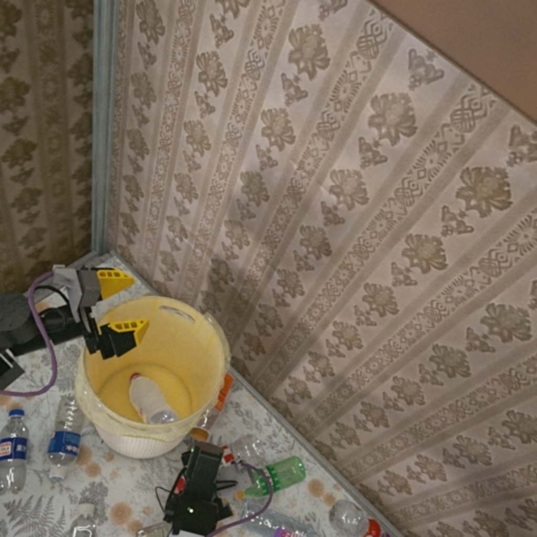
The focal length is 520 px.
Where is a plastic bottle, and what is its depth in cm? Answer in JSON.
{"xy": [156, 399], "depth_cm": 104.6}
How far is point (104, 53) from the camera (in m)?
0.90
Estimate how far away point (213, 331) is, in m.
1.00
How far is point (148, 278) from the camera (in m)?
1.35
